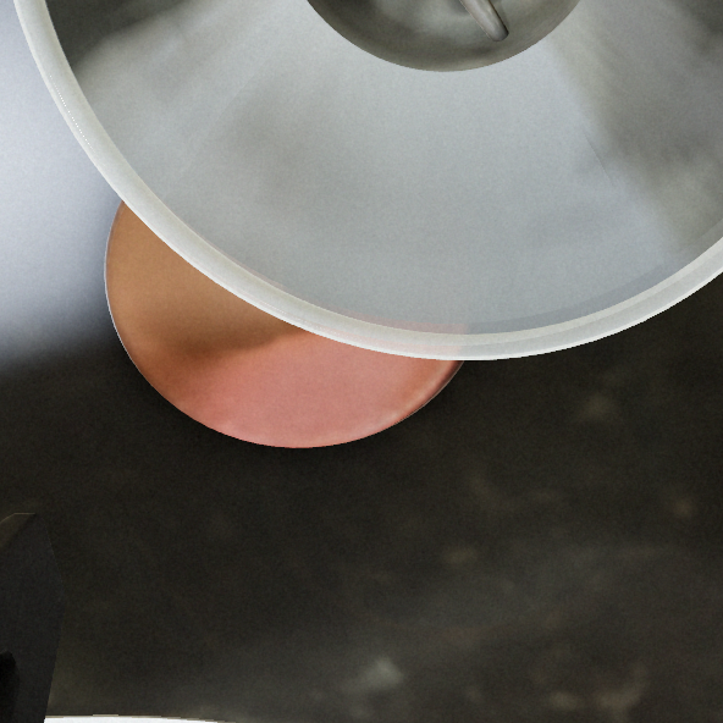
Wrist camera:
The distance from the fingertips to the point at (457, 17) is 3.2 in.
The forward distance from the fingertips along the approach axis to the point at (451, 31) is 2.8 in.
The camera is separated from the point at (413, 7) by 6.9 in.
